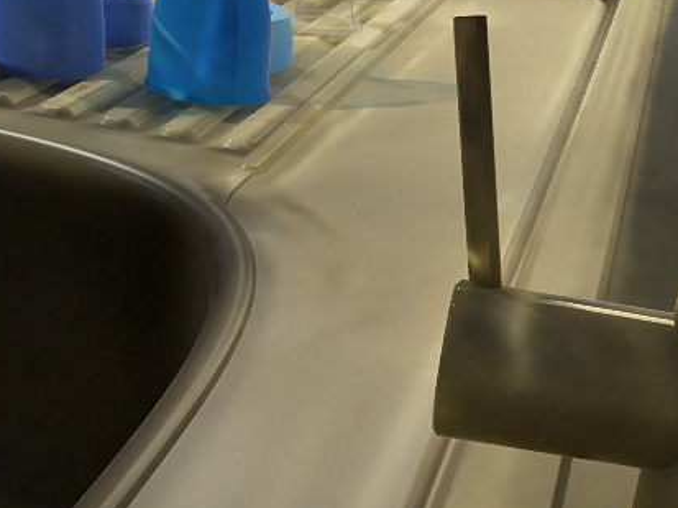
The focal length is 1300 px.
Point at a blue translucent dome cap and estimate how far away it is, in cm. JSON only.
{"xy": [199, 43], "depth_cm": 48.1}
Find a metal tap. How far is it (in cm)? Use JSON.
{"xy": [504, 355], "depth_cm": 20.8}
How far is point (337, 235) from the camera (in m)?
0.400
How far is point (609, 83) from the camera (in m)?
0.580
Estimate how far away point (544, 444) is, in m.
0.214
